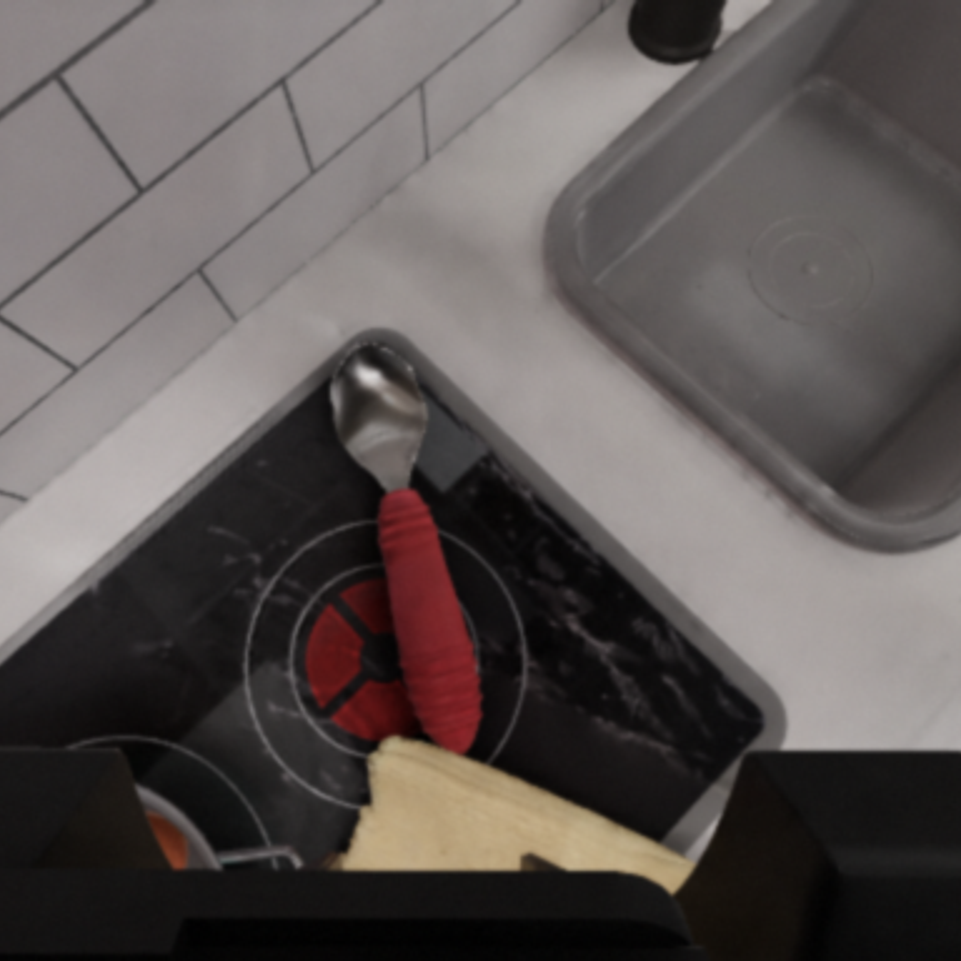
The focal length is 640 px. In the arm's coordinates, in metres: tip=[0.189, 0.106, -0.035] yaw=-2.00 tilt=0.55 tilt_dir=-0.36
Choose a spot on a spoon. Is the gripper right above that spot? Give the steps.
Spoon: pixel (396, 414)
Spot straight below the gripper: (437, 811)
Gap right in the image ≈ -0.015 m
Gap up in the image ≈ 0.126 m
Image right, in the arm's axes = (cos(yaw), sin(yaw)) = (cos(-2.00), sin(-2.00)) = (-0.416, -0.909)
Image up, in the arm's axes = (-sin(yaw), cos(yaw)) = (0.909, -0.416)
Move = gap right × image right + gap up × image up = -0.015 × (-0.416, -0.909) + 0.126 × (0.909, -0.416) = (0.121, -0.039) m
Target = tip + move = (0.189, 0.106) + (0.121, -0.039) = (0.310, 0.067) m
Length of the move = √(0.121² + (-0.039)²) = 0.127 m
Lined up (within 0.02 m)? 0.127 ≥ 0.02, so no
